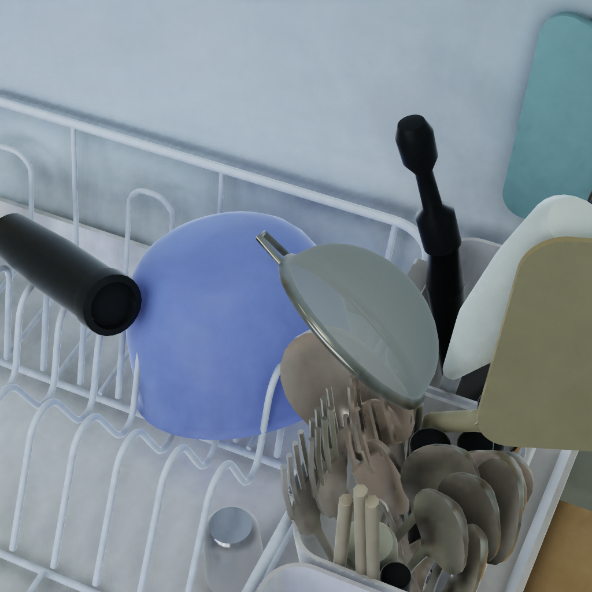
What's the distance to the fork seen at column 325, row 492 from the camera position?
about 55.1 cm
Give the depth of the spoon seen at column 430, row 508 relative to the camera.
about 52.2 cm
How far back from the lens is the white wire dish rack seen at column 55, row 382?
about 69.0 cm
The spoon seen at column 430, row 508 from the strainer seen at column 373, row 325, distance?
about 7.9 cm
